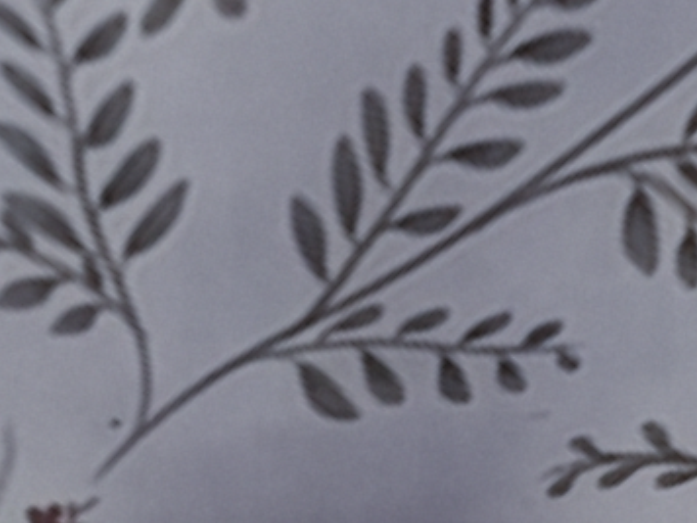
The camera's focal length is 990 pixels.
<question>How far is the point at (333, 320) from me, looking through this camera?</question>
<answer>8.9 centimeters.</answer>
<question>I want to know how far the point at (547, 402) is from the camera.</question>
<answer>The camera is 9.0 centimeters from the point at (547, 402).</answer>
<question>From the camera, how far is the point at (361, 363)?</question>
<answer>The camera is 9.0 centimeters from the point at (361, 363).</answer>
